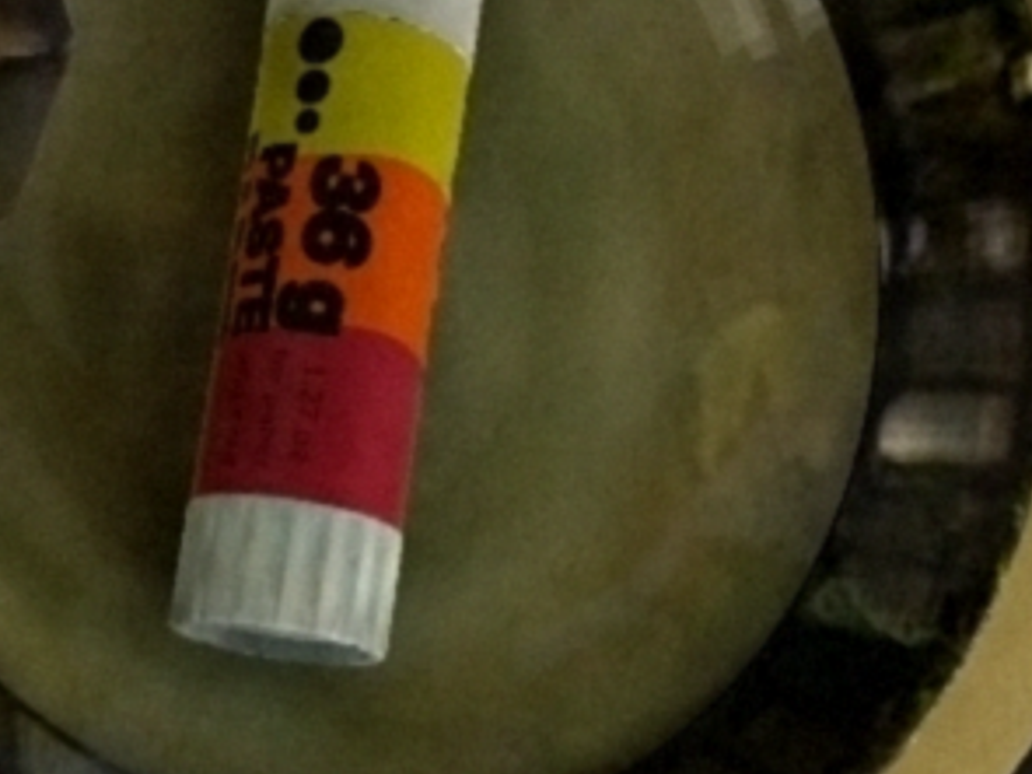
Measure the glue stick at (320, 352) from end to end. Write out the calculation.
Real size ≈ 8.7 cm
Opposite edges: (274, 657), (373, 14)
Size in the image = √((373 − 274)² + (657 − 14)²) = 651 px
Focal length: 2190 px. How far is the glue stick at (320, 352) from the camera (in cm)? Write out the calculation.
Distance = focal length × real size ÷ size in the image = 2190 × 8.7 ÷ 651 = 29.3 cm
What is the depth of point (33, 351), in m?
0.30
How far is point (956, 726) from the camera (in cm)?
38.6
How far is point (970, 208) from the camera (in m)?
0.33
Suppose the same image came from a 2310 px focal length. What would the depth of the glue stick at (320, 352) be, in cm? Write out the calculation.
Distance = focal length × real size ÷ size in the image = 2310 × 8.7 ÷ 651 = 30.9 cm
